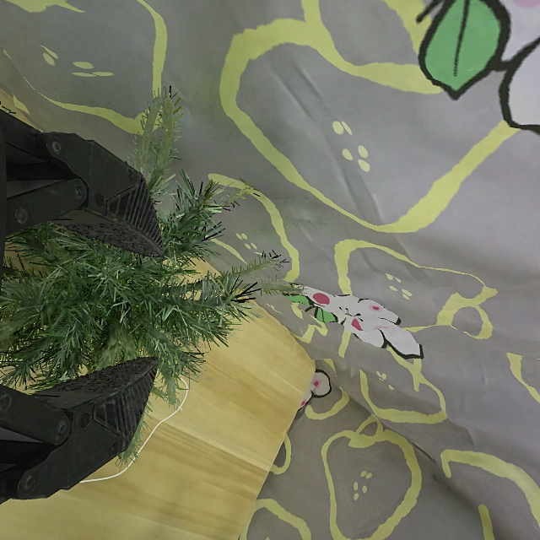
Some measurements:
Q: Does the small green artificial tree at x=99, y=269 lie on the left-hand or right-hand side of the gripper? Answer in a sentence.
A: With the gripper as reference, the small green artificial tree sits to the left.
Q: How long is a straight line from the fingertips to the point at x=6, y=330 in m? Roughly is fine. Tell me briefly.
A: Distance from the fingertips to the point at x=6, y=330: 0.13 m.
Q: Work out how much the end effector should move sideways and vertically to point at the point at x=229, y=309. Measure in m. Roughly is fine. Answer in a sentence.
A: The in-plane displacement between the gripper axis and the point at x=229, y=309 amounts to 0.03 m to the right and 0.00 m down.
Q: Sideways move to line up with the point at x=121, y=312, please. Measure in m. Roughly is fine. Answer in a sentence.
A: The off-center distance of the point at x=121, y=312 from the gripper centerline is 0.06 m to the left.
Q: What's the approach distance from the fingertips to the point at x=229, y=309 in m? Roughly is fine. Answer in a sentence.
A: Looking down the gripper's axis, the fingertips are behind the point at x=229, y=309 by 0.03 m.
